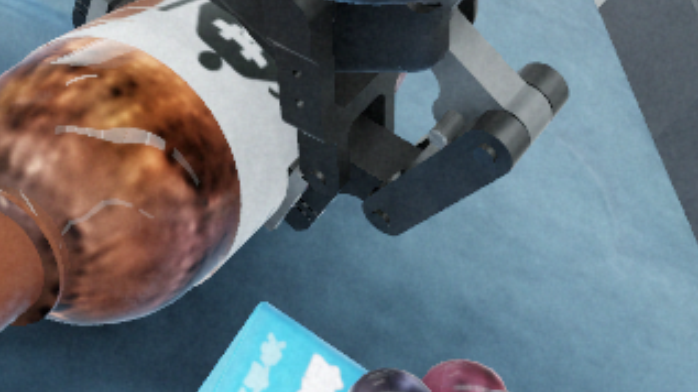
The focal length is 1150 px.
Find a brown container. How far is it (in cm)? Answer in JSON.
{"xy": [97, 128], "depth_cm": 24.0}
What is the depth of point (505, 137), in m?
0.231
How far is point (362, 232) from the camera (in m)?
0.372
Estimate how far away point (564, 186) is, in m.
0.474
